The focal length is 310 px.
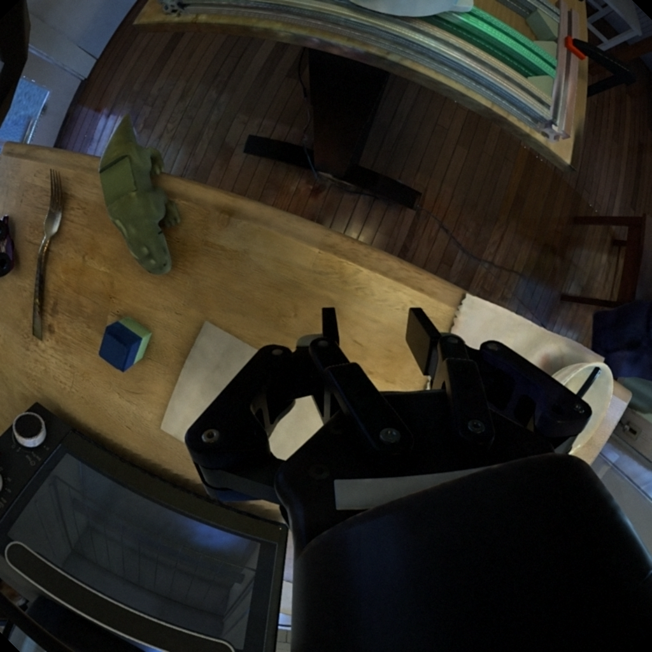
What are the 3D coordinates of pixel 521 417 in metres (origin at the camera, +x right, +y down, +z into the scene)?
(0.082, 0.038, 0.107)

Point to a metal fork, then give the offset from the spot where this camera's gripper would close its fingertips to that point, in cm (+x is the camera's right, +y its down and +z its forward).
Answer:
(52, 214), offset (-32.1, -11.9, 5.3)

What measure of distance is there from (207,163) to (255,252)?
3.418 ft

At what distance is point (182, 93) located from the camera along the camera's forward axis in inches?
36.60

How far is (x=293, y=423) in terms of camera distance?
0.295 metres

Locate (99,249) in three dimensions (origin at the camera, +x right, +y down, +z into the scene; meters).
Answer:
(-0.225, -0.075, 0.242)

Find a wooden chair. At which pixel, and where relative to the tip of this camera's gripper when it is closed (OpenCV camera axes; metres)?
(639, 237), offset (1.212, -0.349, 0.553)

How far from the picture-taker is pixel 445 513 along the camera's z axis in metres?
0.035

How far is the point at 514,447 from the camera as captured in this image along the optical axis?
2.86 inches

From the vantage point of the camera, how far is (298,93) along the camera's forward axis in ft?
3.166

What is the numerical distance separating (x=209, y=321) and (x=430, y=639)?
27.5 centimetres

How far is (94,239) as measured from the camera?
239mm

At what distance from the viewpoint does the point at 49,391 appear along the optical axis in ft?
0.921

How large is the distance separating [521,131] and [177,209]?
392 mm

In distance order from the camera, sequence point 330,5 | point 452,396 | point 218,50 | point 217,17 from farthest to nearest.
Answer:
point 218,50 → point 217,17 → point 330,5 → point 452,396

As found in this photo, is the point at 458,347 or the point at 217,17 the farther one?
the point at 217,17

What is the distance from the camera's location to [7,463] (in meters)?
0.176

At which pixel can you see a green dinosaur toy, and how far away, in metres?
(121, 169), 0.178 metres

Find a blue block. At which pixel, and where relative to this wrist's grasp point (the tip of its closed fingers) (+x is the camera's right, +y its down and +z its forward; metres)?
[114, 344], offset (-0.208, 0.017, 0.051)

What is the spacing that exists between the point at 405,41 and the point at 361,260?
9.52 inches

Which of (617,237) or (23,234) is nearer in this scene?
(23,234)
